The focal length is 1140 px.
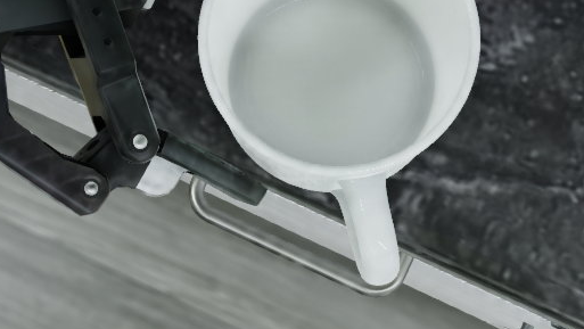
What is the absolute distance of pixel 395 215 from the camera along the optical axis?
0.401 m

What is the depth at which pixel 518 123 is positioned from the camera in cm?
40.4

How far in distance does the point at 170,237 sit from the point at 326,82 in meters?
0.895

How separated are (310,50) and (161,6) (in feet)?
0.188

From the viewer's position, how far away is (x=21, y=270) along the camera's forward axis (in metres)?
1.273

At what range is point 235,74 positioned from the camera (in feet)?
1.301

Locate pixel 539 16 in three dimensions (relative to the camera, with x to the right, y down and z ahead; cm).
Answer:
(8.8, -5.3, 40.7)

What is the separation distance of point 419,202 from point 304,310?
2.879ft

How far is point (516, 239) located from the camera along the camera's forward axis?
400 mm

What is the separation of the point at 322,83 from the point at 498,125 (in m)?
0.064

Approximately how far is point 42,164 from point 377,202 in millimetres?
95

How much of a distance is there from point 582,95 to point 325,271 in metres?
0.168

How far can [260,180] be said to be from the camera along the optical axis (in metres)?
0.409

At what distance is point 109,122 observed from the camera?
12.75 inches

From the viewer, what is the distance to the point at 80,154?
0.336 m

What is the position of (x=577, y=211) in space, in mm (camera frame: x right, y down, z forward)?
(100, 16, 401)

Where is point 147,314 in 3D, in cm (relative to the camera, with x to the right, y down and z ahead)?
(-16.1, 16.7, 126.7)

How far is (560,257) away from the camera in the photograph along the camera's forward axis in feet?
1.310
